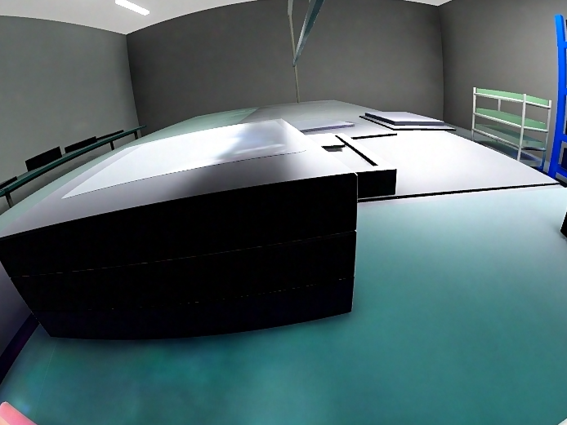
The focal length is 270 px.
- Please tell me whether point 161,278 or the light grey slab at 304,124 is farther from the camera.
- The light grey slab at 304,124.
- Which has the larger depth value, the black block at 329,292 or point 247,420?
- The black block at 329,292.
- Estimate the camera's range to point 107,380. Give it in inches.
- 5.5 inches.
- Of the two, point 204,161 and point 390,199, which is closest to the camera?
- Point 204,161.
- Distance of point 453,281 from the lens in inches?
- 7.8 inches.
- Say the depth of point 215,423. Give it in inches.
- 4.7 inches.
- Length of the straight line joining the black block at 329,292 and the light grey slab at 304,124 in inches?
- 36.3 inches.
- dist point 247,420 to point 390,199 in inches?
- 13.3 inches.
